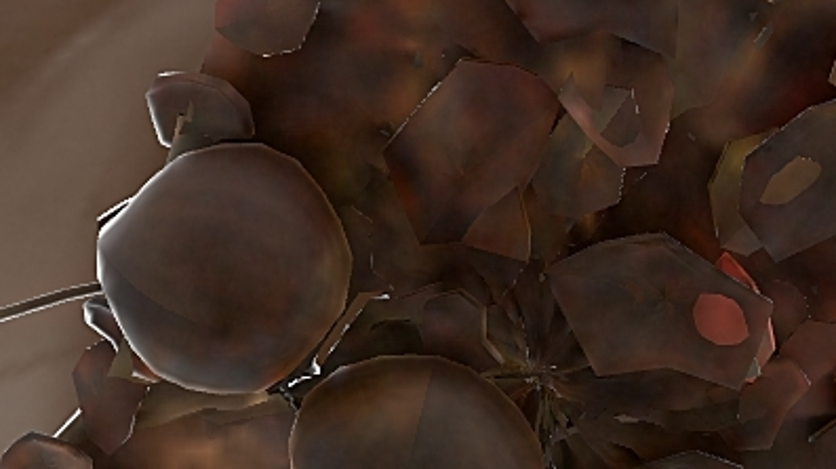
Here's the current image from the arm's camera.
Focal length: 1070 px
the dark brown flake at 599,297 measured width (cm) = 2.2
